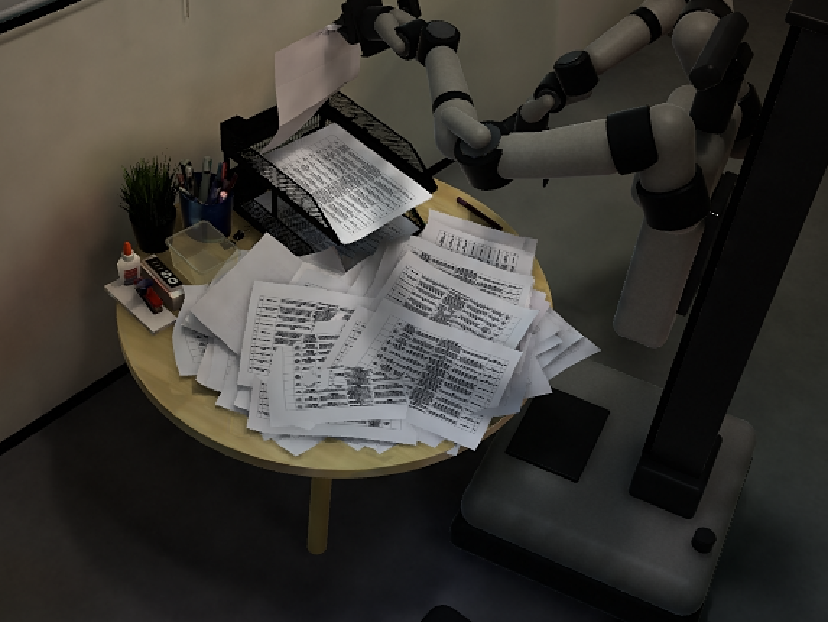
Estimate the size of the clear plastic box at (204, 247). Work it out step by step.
Actual size ≈ 10.1 cm
Edge pixels: (180, 272), (220, 232)
Size in pixels = √((220 - 180)² + (272 - 232)²) = 57 px
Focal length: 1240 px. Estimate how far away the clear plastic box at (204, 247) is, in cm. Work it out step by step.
Distance = focal length · actual size / size in pixels = 1240 · 10.1 / 57 = 219.7 cm
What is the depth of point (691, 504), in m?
2.27
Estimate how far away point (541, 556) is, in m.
2.31
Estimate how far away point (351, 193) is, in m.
2.28
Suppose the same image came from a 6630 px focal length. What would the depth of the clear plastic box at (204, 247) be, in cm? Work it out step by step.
Distance = focal length · actual size / size in pixels = 6630 · 10.1 / 57 = 1174.8 cm
